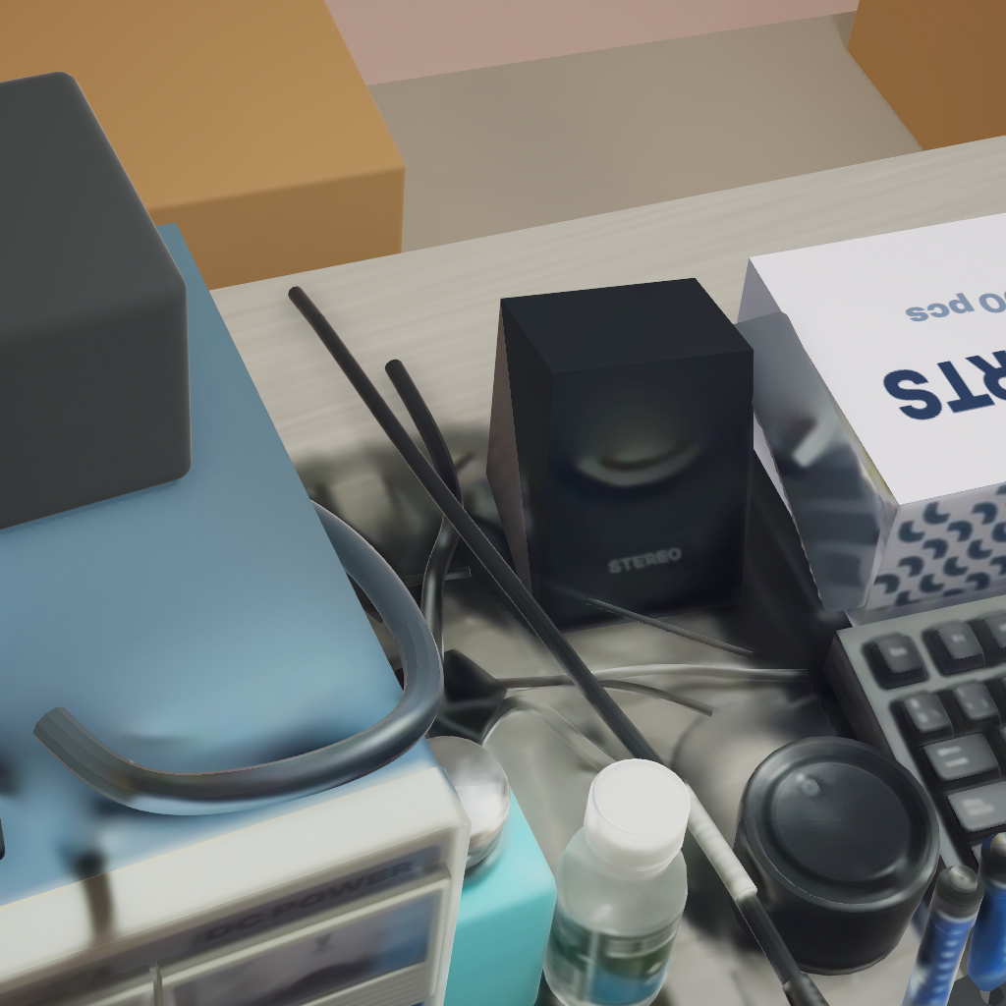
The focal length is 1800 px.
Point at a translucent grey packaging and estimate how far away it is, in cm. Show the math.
Location: (785, 371)
Edges: (768, 314), (867, 594)
Apparent span = sqrt((867 - 768)^2 + (594 - 314)^2) = 297 px
Real span ≈ 11.0 cm
Depth = focal length * real span / apparent span = 1800 * 11.0 / 297 = 66.7 cm
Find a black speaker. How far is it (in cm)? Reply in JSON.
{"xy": [602, 403], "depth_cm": 63.9}
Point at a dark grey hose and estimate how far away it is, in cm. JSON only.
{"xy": [289, 787], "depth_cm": 38.2}
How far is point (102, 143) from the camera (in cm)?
42.4
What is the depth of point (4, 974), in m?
0.358
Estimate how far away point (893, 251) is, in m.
0.709
